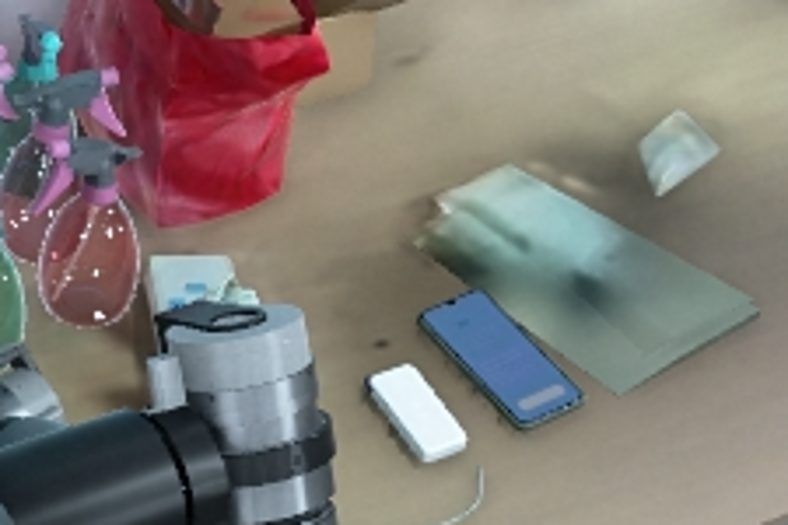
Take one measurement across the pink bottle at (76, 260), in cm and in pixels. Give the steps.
Actual size: about 8.6 cm
Edges: (39, 260), (139, 260)
Apparent size = 139 - 39 = 100 px
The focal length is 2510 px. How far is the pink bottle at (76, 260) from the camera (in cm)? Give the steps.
Depth = focal length * actual size / apparent size = 2510 * 8.6 / 100 = 215.9 cm
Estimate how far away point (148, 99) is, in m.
2.245
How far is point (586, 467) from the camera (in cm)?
221.0
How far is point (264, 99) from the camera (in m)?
2.237
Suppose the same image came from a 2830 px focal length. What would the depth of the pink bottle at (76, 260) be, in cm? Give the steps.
Depth = focal length * actual size / apparent size = 2830 * 8.6 / 100 = 243.4 cm
